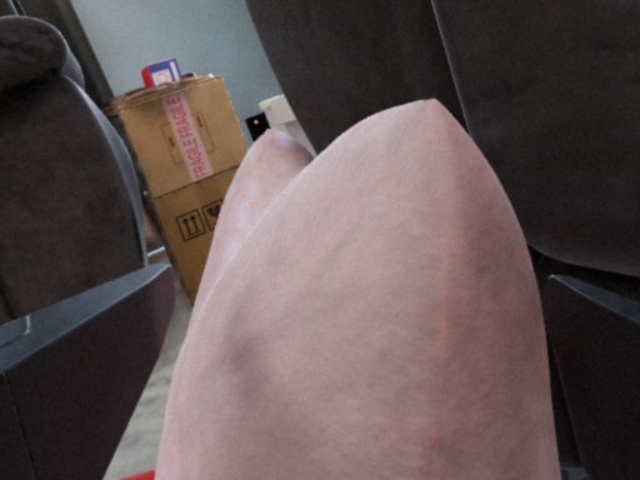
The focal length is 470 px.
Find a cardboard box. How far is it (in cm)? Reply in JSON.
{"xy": [194, 135], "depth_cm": 97.4}
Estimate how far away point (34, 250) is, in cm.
69.9
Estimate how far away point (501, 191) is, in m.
0.077
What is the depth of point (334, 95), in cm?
31.4
